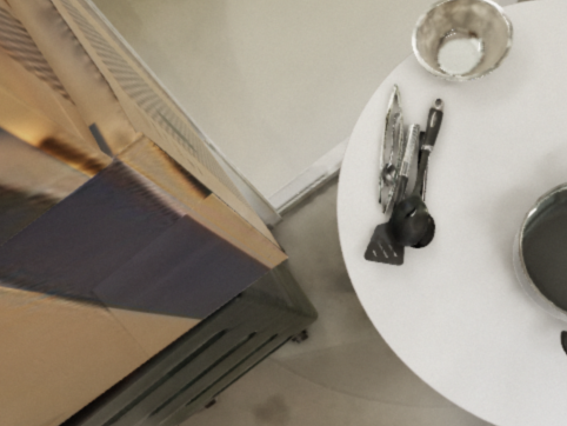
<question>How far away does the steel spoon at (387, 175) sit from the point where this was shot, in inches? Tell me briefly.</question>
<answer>Roughly 42.0 inches from the viewpoint.</answer>
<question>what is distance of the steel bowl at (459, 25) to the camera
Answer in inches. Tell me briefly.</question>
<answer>Depth: 43.5 inches.</answer>
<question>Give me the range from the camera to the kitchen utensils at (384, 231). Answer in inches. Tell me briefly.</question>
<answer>40.6 inches.</answer>
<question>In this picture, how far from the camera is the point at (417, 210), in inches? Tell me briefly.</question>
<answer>The camera is 41.0 inches from the point at (417, 210).</answer>
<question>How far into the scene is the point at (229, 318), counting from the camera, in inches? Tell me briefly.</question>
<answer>Maybe 38.2 inches.</answer>
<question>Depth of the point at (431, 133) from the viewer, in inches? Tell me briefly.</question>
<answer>Approximately 41.3 inches.</answer>
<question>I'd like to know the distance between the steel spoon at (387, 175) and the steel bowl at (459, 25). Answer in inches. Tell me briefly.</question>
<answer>Approximately 14.8 inches.</answer>
